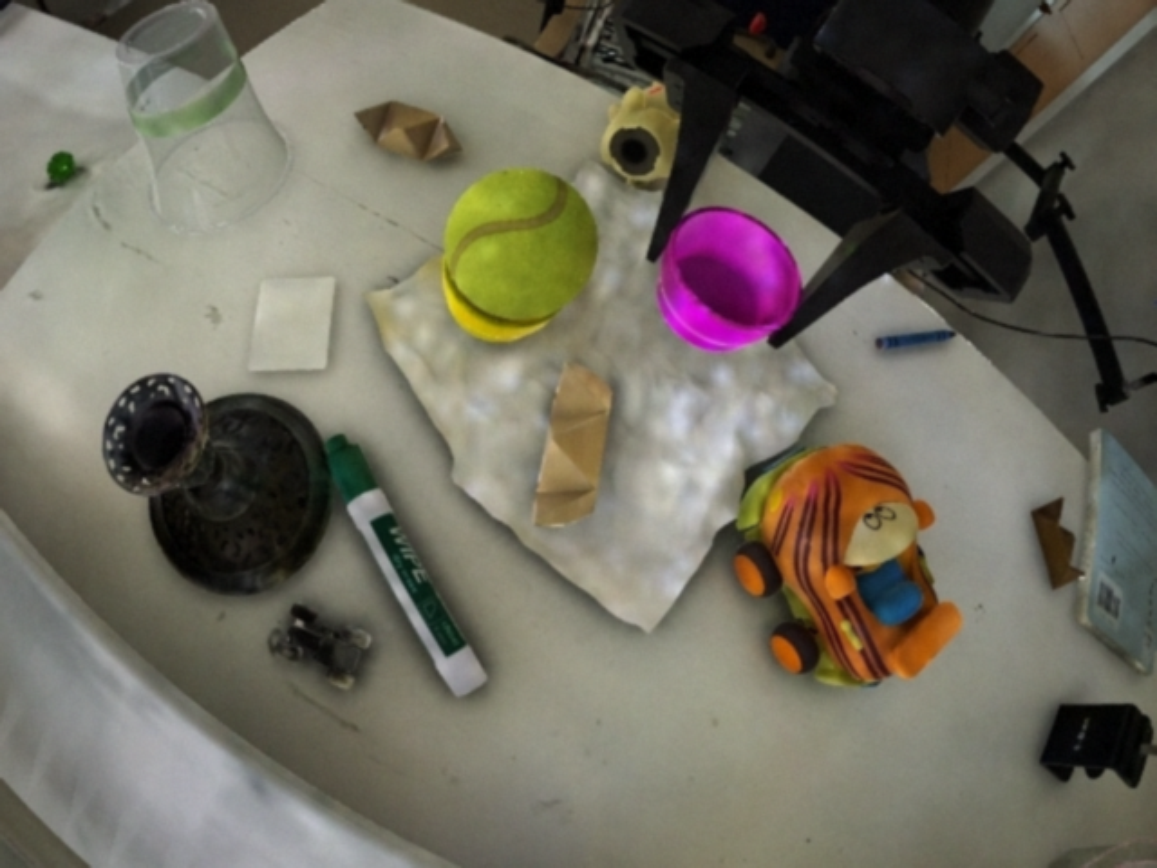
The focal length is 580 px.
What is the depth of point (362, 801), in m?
0.20
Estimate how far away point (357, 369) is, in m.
0.26
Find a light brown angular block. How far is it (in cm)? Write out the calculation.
Position in the image: (584, 438)
Edges: (546, 442), (603, 453)
Span in the image = sqrt((603 - 546)^2 + (453 - 442)^2) = 58 px
Real span ≈ 2.4 cm
Distance from the camera = focal length * real span / span in the image = 580 * 2.4 / 58 = 24.0 cm
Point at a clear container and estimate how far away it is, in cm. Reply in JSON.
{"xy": [181, 116], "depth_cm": 20.2}
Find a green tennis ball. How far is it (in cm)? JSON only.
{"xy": [537, 234], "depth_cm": 20.1}
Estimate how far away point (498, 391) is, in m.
0.27
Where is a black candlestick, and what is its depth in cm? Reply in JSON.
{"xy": [223, 469], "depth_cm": 19.6}
